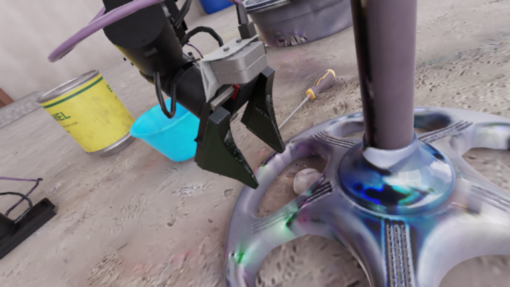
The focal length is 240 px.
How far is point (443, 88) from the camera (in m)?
0.439
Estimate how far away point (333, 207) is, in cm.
23.9
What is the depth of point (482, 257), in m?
0.230
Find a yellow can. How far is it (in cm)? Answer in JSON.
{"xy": [89, 94], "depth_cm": 62.7}
